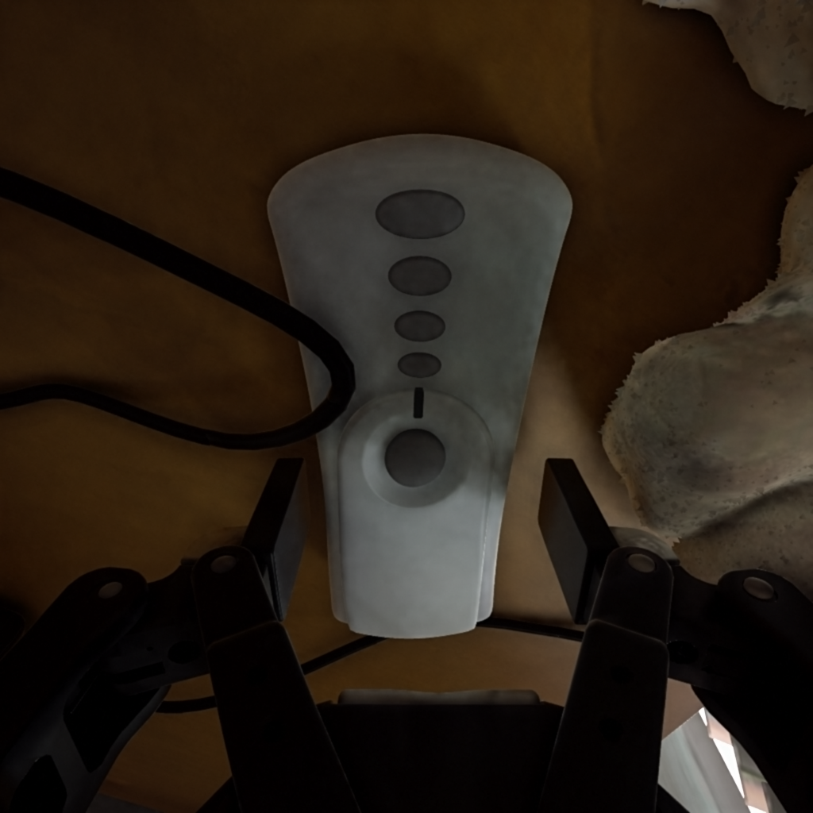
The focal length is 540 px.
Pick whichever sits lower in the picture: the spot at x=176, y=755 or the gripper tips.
the spot at x=176, y=755
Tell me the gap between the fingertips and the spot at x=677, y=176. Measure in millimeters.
97 millimeters
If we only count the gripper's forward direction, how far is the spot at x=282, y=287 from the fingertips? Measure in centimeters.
0.9 centimeters
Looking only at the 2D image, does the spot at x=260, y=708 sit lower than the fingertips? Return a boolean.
true
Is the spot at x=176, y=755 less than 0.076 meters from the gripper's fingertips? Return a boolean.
false
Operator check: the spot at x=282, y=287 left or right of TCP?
left
